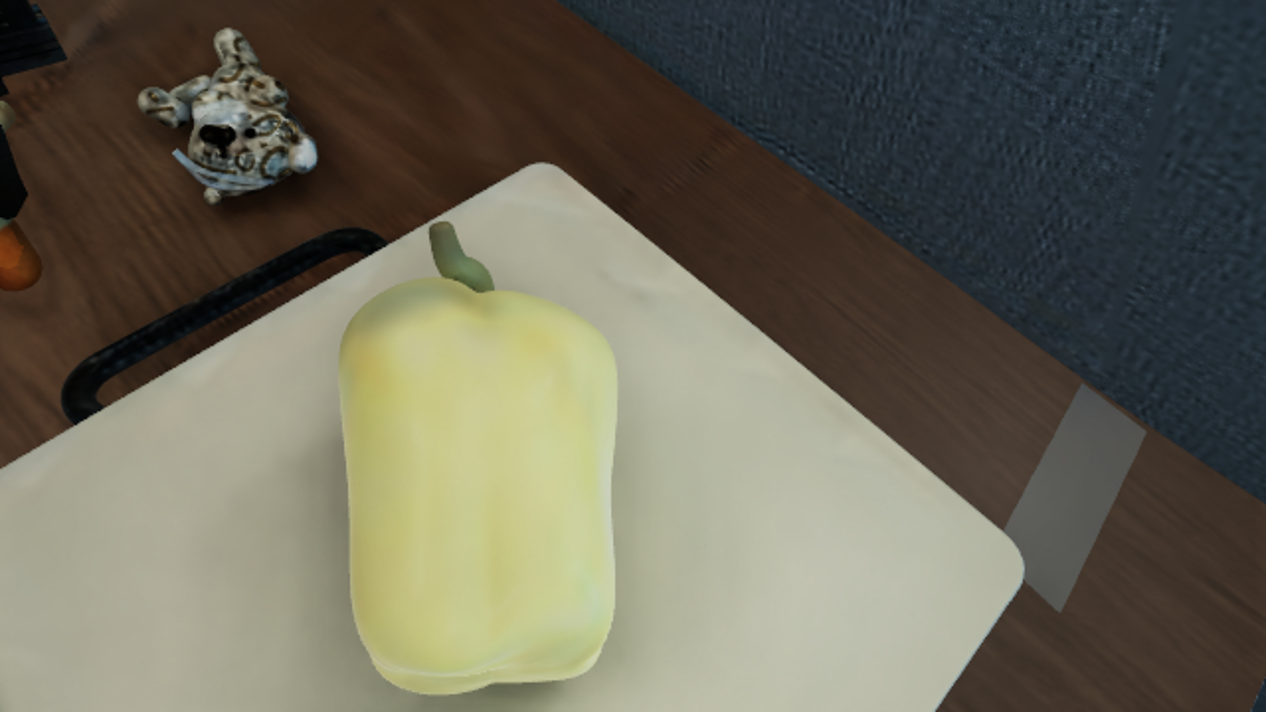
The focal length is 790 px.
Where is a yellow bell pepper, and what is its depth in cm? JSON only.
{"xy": [440, 465], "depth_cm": 10.8}
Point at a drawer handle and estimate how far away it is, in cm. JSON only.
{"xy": [283, 267], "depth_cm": 25.5}
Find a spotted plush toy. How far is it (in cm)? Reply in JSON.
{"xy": [226, 103], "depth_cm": 30.1}
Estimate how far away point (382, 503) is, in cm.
10.9
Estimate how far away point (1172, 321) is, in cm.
28.3
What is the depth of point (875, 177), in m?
0.34
